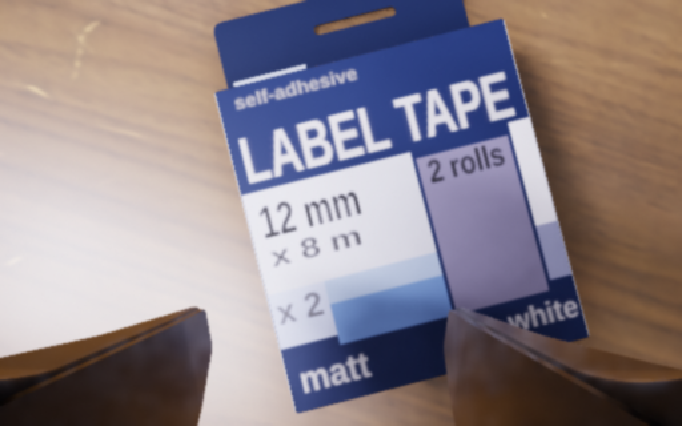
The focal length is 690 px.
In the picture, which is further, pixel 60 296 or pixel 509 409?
pixel 60 296

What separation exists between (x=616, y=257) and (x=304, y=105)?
0.11m

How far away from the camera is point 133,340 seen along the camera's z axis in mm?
90

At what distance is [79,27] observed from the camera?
0.22m

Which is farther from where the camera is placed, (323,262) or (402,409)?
(402,409)

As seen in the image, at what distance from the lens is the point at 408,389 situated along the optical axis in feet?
0.69

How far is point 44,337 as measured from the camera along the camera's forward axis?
0.21 m

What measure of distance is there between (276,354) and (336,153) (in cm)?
7.0

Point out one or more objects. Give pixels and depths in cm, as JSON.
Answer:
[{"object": "label tape box", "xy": [358, 131], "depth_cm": 17.8}]

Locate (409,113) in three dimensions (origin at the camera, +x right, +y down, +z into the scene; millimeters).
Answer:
(18, -26, 178)

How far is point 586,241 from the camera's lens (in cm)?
21.3

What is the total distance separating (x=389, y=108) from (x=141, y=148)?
8.3 centimetres

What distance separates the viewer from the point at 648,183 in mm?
214

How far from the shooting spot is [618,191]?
0.702ft

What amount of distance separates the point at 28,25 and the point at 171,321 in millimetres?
151

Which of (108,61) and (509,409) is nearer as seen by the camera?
(509,409)

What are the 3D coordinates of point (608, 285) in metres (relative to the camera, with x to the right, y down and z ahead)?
(0.082, 0.022, 0.213)

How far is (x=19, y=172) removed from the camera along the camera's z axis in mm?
215
